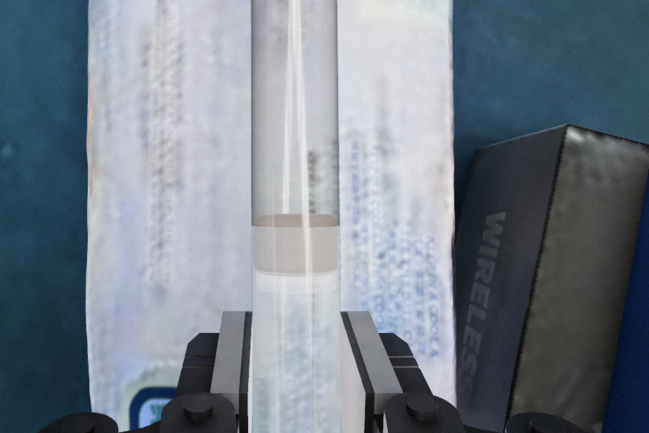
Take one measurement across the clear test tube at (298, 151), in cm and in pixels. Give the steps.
Physical size: about 1.9 cm
Edge pixels: (251, 151), (338, 151)
Size in the image = 338 - 251 = 87 px
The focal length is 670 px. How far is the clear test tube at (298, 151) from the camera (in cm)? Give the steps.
Depth = focal length * physical size / size in the image = 670 * 1.9 / 87 = 14.6 cm
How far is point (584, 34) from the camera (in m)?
0.259
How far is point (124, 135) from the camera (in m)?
0.202
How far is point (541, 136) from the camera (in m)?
0.193
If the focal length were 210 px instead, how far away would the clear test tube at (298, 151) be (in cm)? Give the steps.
Depth = focal length * physical size / size in the image = 210 * 1.9 / 87 = 4.6 cm
